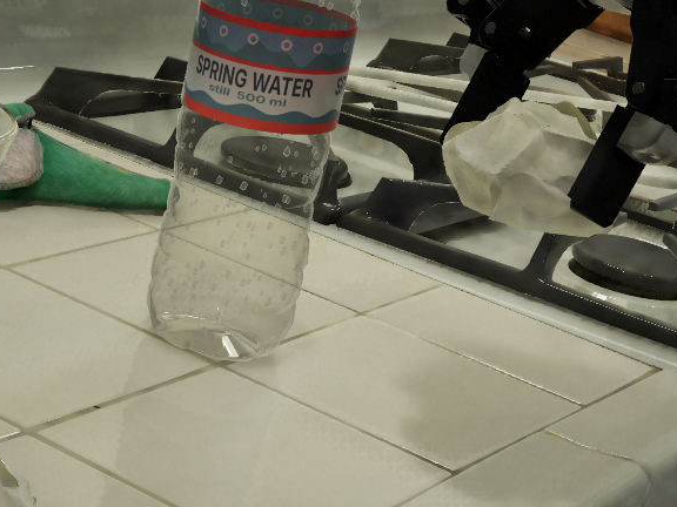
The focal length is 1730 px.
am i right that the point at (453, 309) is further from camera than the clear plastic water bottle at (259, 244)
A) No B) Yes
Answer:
B
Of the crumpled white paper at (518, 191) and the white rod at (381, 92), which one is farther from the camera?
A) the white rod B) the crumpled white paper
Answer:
A
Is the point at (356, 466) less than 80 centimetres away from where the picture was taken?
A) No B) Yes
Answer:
B
